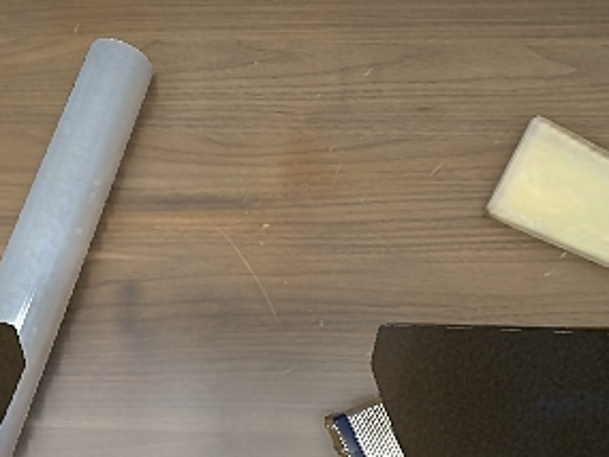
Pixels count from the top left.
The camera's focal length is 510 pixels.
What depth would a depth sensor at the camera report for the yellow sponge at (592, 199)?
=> 37.4 centimetres
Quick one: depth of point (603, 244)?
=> 36.4 centimetres
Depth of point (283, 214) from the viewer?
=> 35.2 centimetres
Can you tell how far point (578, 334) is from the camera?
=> 5.4 centimetres
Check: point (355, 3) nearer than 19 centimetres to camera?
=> No
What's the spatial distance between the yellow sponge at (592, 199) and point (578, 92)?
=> 9.1 centimetres
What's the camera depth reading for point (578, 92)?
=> 41.7 centimetres
